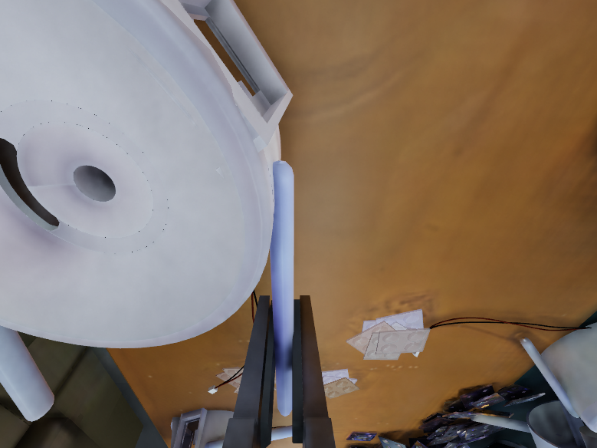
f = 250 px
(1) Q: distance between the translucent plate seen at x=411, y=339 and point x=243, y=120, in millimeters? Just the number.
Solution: 190
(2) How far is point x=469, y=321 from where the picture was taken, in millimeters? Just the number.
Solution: 203
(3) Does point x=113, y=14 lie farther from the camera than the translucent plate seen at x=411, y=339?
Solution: no
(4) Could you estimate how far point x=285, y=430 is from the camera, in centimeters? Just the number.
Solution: 27.2
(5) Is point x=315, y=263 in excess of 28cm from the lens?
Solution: no
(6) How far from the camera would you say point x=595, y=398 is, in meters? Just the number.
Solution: 0.197
